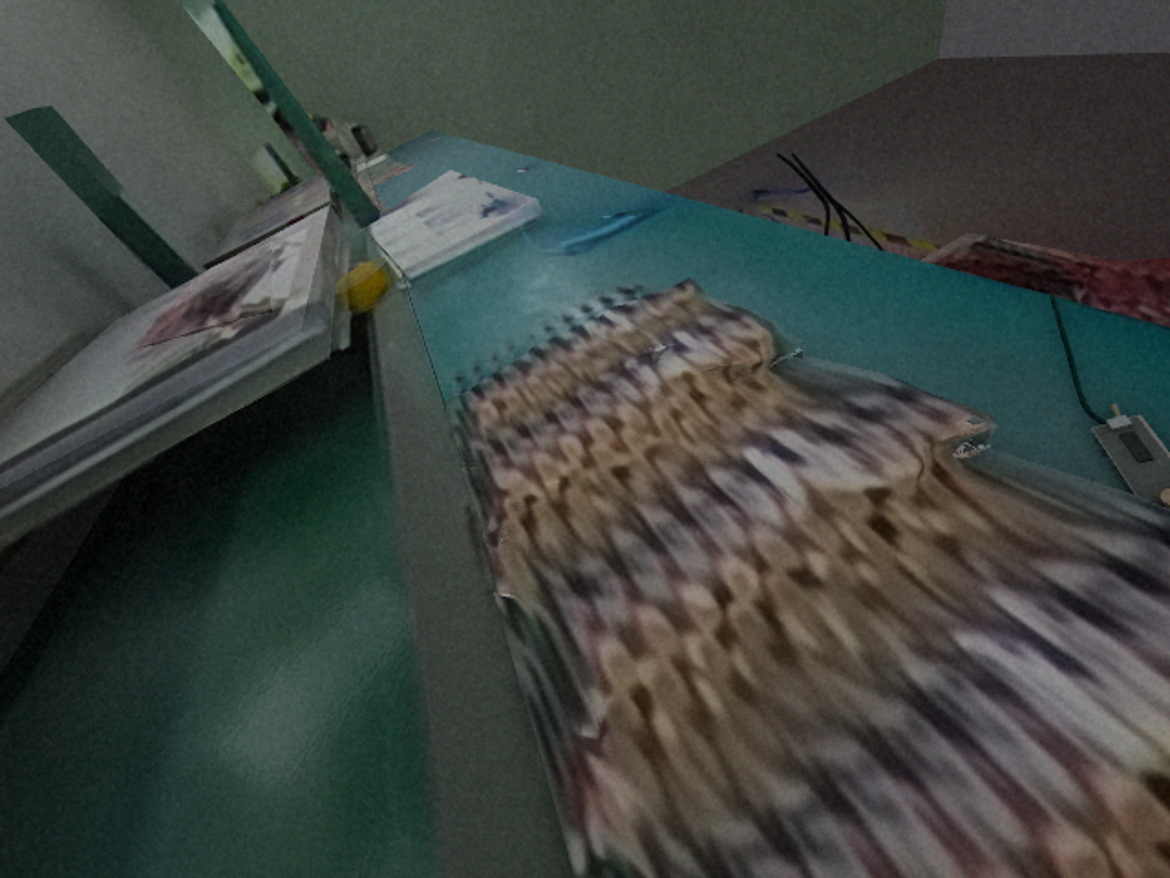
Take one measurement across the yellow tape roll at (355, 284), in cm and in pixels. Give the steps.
Physical span: about 8.0 cm
Opposite edges: (339, 301), (391, 267)
Span in pixels = sqrt((391 - 339)^2 + (301 - 267)^2) = 62 px
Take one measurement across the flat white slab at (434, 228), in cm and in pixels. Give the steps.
Physical span: about 20.2 cm
Opposite edges: (387, 256), (505, 188)
Span in pixels = sqrt((505 - 387)^2 + (256 - 188)^2) = 136 px
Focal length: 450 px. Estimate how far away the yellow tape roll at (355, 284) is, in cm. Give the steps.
Depth = focal length * physical span / span in pixels = 450 * 8.0 / 62 = 58.1 cm
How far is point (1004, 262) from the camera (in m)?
0.55
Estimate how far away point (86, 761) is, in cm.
25.2
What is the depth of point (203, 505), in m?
0.41
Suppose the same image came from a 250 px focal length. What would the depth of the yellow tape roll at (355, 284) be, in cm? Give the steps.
Depth = focal length * physical span / span in pixels = 250 * 8.0 / 62 = 32.3 cm
